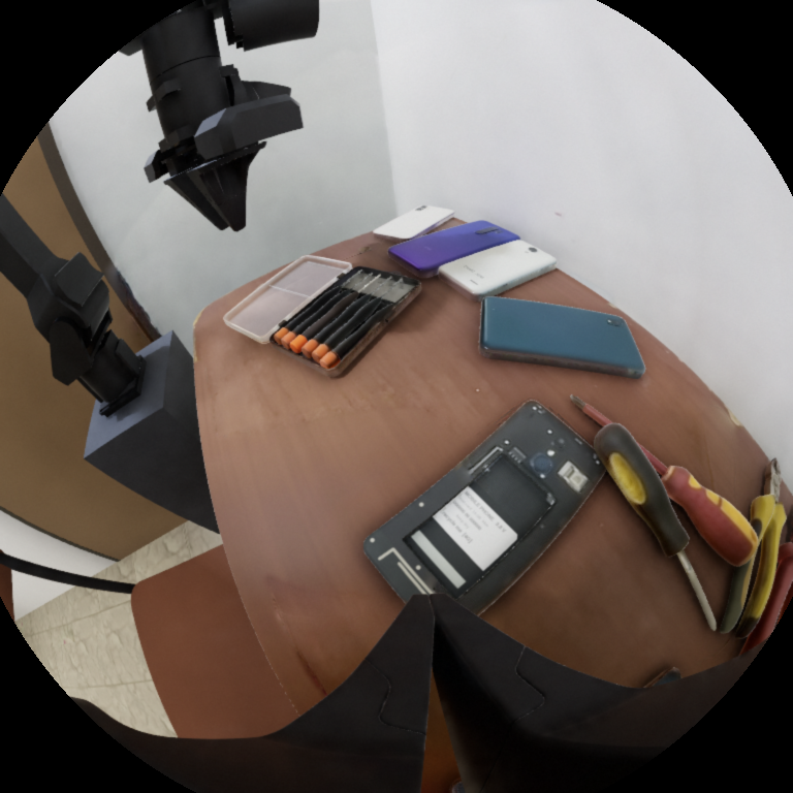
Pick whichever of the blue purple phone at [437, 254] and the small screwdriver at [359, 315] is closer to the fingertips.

The small screwdriver.

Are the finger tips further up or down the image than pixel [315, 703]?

Up.

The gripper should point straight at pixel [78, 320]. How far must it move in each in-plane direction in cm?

29 cm left, 13 cm up.

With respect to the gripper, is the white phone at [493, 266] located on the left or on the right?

Right.

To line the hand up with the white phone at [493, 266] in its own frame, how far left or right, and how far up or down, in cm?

9 cm right, 21 cm up.

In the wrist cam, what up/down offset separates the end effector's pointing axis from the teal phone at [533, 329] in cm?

12 cm up.

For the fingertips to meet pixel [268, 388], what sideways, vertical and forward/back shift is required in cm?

11 cm left, 8 cm up, 16 cm forward.

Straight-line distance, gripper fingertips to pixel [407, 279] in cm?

About 28 cm.

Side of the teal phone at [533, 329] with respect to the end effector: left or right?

Right.

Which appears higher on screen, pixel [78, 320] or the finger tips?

Pixel [78, 320].

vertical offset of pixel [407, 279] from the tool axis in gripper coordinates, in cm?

19 cm up.

